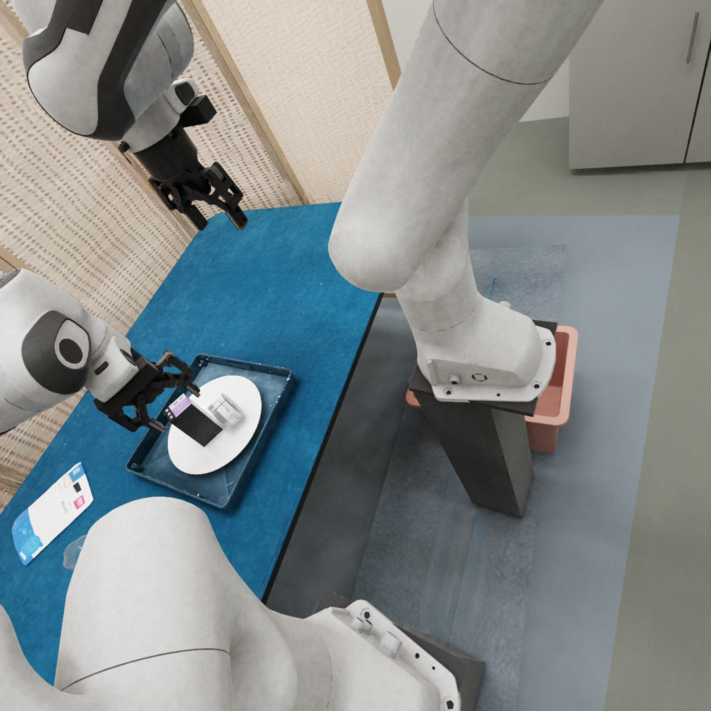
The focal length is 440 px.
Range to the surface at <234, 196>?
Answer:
The camera is 63.2 cm from the surface at <234, 196>.
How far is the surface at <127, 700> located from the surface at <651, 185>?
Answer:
They're about 212.4 cm apart.
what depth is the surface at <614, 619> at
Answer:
The depth is 103.4 cm.
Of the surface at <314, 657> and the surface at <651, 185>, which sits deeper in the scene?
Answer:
Probably the surface at <651, 185>.
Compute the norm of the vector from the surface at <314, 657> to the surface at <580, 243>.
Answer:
Looks like 170.8 cm.
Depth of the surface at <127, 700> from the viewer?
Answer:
It's 25.0 cm away.
